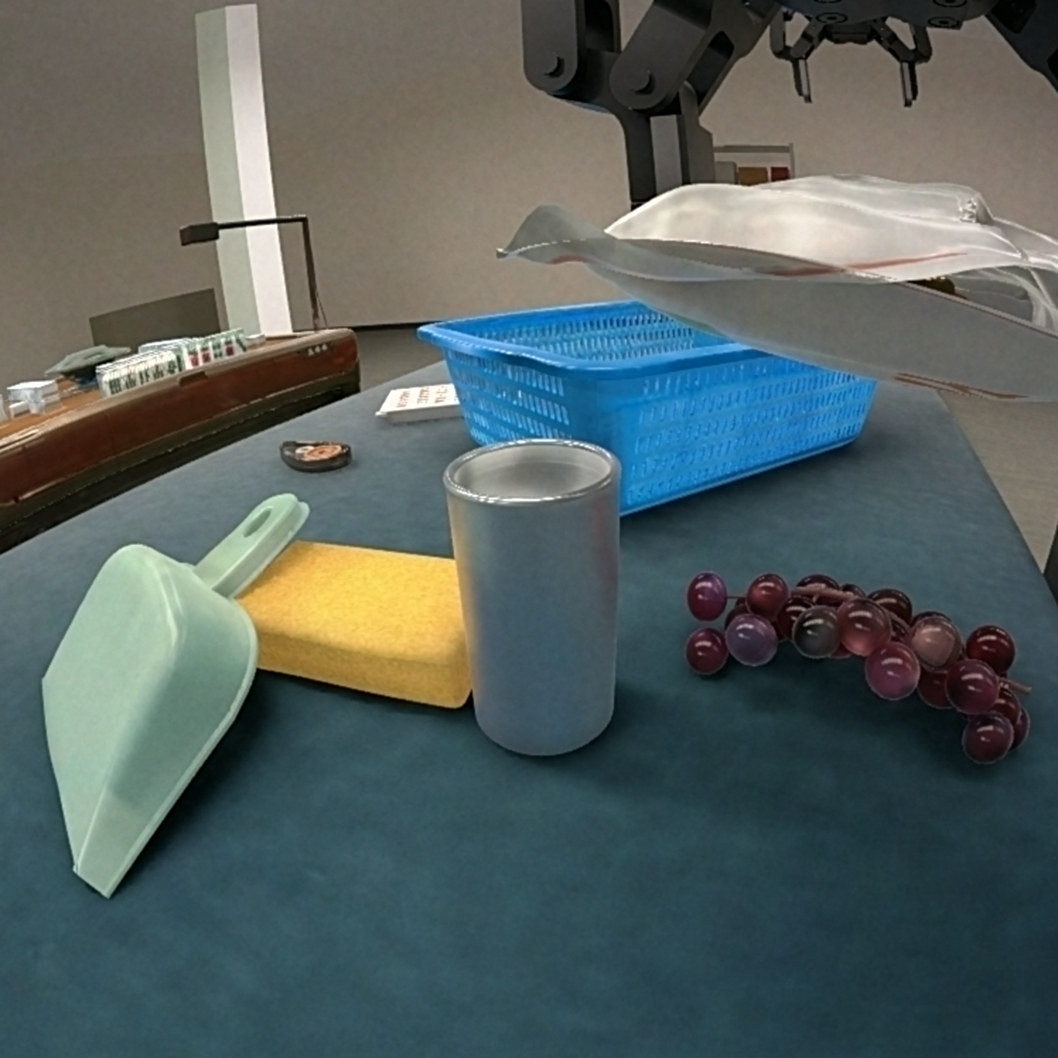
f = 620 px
depth at the dark red grapes at (843, 620): 18.3 centimeters
width across the cup at (565, 532): 5.0 centimeters
est. distance the white snack packet at (812, 255) to the cup at (565, 532): 11.4 centimeters
